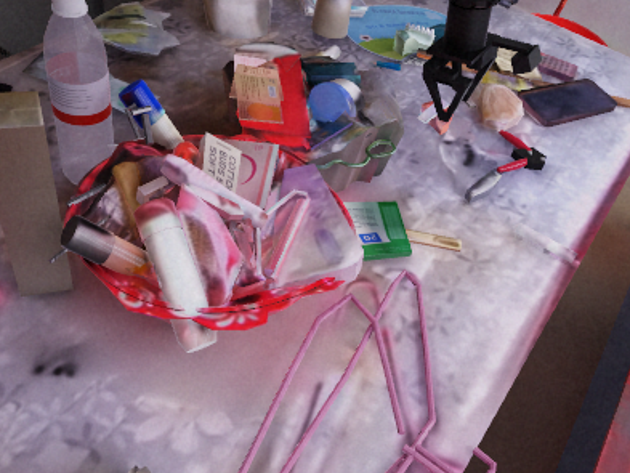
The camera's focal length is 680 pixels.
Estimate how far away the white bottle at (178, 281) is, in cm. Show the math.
True size ≈ 8.4 cm
Edge pixels: (161, 230), (190, 315)
Size in pixels = √((190 − 161)² + (315 − 230)²) = 90 px
Distance = focal length × true size / size in pixels = 680 × 8.4 / 90 = 63.5 cm
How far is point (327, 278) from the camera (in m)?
0.674
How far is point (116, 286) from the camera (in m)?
0.625
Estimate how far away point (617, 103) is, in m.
1.145
